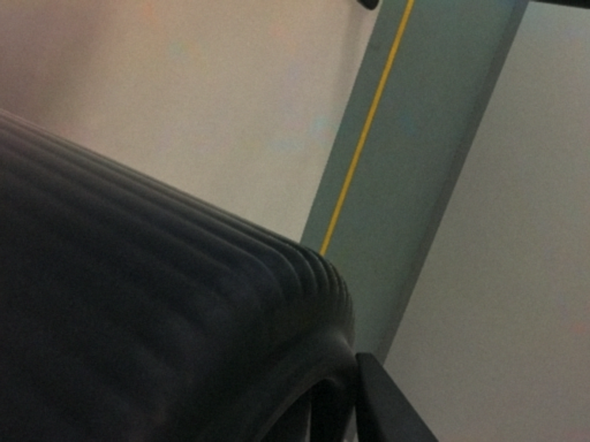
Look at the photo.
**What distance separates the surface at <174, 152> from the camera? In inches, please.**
12.2 inches.

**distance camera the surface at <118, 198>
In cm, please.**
9.0 centimeters.

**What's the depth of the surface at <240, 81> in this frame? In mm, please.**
335 millimeters.

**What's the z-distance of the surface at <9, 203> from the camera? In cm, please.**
8.7 centimeters.

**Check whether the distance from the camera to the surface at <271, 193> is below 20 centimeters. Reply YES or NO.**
NO.

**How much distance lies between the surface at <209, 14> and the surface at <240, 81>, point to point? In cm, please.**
5.5 centimeters.

